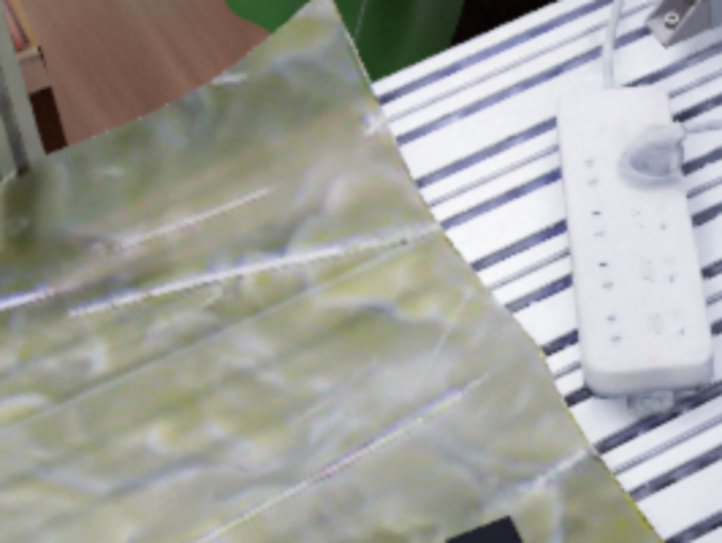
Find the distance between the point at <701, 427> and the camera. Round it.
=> 1.6 metres
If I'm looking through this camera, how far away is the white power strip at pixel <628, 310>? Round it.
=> 1.6 metres
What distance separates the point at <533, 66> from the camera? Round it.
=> 1.8 metres
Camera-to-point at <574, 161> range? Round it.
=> 1.7 metres
